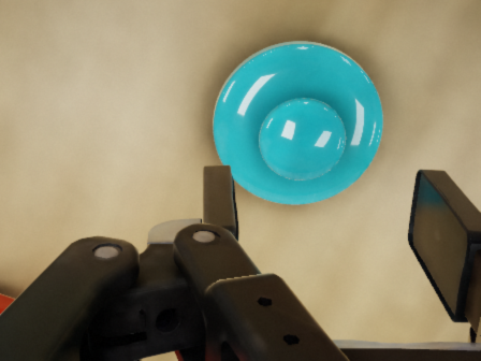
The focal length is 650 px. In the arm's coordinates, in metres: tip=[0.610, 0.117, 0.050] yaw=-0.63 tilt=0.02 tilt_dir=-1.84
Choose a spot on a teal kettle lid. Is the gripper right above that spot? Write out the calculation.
Teal kettle lid: at (302, 118)
Spot straight below the gripper: (304, 151)
Gap right in the image ~ -0.002 m
Gap up in the image ~ 0.011 m
Image right, in the arm's axes = (cos(yaw), sin(yaw)) = (cos(-0.63), sin(-0.63)) = (0.808, -0.589)
Image up, in the arm's axes = (-sin(yaw), cos(yaw)) = (0.589, 0.808)
Move = gap right * image right + gap up * image up = -0.002 * (0.808, -0.589) + 0.011 * (0.589, 0.808) = (0.005, 0.010) m
Target = tip + move = (0.610, 0.117) + (0.005, 0.010) = (0.615, 0.127) m
Distance to move = sqrt(0.005**2 + 0.010**2) = 0.011 m
Lined up (within 0.02 m)? 0.011 < 0.02, so yes
